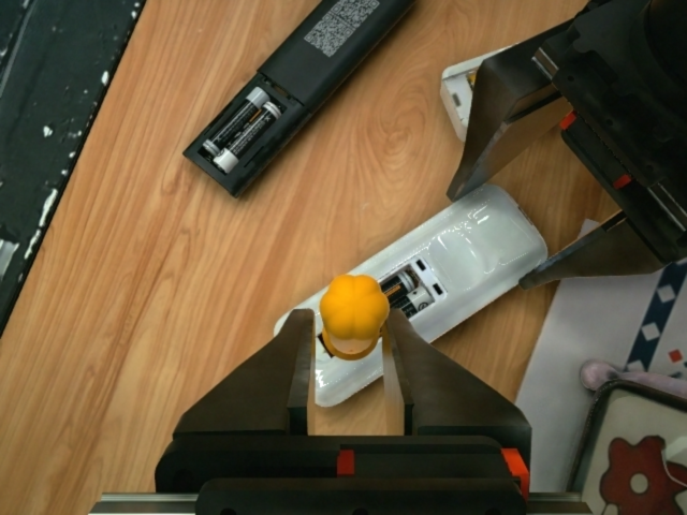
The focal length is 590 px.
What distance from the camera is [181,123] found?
327mm

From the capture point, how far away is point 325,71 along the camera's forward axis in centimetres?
30.9

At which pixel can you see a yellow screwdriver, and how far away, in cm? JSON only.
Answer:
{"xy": [362, 303], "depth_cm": 13.4}

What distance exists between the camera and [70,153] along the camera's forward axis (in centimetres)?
32.6

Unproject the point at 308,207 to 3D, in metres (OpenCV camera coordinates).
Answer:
(-0.018, -0.026, 0.309)

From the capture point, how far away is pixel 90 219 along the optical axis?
0.319 metres

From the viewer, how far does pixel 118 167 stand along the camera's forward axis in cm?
32.4

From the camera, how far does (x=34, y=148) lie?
0.329 m

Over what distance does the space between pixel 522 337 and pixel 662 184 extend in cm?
11.2

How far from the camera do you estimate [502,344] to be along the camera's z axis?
0.285 m

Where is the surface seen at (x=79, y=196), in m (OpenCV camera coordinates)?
(-0.144, -0.033, 0.322)

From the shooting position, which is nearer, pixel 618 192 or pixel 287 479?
pixel 287 479

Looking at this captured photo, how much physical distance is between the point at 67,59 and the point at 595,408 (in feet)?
1.090

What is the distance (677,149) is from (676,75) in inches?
0.93

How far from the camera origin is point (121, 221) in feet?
1.040

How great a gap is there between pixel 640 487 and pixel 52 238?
1.020ft

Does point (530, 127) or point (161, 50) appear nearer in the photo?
point (530, 127)

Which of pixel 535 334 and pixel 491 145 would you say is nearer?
pixel 491 145
